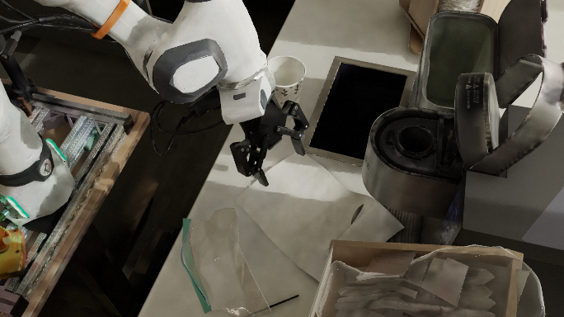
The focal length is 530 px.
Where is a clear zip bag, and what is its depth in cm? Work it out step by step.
Location: (226, 290)
Endpoints: (203, 219), (236, 316)
Size in the image = sqrt((236 - 203)^2 + (316 - 219)^2) = 102 px
True size ≈ 17.7 cm
Depth = focal length * true size / size in the image = 530 * 17.7 / 102 = 92.0 cm
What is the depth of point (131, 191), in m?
2.10
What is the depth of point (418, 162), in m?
0.70
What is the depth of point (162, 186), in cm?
210.7
